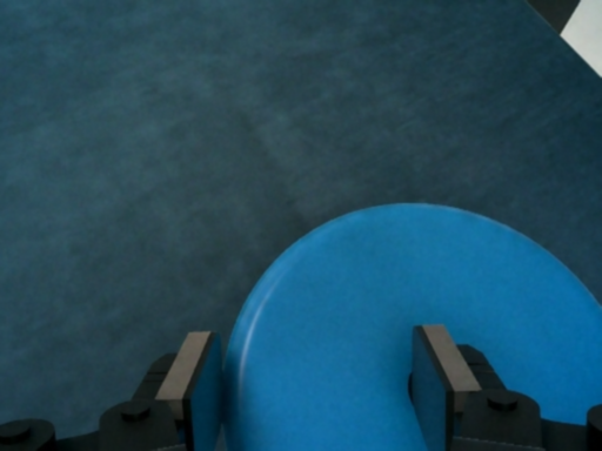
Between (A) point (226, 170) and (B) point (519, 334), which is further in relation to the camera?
(A) point (226, 170)

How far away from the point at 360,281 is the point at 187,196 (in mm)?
84

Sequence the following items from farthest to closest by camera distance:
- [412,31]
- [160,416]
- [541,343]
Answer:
[412,31], [541,343], [160,416]

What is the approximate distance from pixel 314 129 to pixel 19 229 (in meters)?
0.110

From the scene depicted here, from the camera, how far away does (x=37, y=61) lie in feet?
0.810

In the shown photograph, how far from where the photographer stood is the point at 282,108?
0.246m

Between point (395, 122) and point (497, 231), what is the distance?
85 millimetres

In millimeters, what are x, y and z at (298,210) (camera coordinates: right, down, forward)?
(-1, -5, 226)

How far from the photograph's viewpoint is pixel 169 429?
0.104 m

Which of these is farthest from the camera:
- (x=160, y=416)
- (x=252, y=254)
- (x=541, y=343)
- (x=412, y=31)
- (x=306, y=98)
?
(x=412, y=31)

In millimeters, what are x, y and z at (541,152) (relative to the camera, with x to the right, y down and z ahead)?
(93, -28, 247)

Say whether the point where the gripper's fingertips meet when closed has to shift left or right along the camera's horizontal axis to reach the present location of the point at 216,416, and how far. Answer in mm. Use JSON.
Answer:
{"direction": "left", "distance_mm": 23}

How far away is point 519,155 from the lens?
0.245m

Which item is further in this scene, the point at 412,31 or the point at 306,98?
the point at 412,31

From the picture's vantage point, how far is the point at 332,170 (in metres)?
0.235

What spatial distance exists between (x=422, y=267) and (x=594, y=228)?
0.322 feet

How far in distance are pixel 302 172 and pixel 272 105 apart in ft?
0.105

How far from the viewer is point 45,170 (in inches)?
8.85

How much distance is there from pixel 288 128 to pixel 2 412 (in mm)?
135

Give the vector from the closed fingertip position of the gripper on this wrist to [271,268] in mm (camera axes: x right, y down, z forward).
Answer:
(-12, -24, 18)

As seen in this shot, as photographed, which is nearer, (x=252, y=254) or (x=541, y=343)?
(x=541, y=343)

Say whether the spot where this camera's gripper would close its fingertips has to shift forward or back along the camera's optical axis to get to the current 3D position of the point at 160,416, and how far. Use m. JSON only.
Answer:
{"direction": "back", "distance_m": 0.041}

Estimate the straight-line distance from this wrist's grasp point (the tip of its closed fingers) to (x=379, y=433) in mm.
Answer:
20

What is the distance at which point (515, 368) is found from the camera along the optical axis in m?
0.160

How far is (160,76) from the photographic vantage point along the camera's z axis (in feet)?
0.815

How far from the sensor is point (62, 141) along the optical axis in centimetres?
23.1

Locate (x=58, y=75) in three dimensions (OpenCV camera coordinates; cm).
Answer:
(-9.3, -5.7, 24.5)
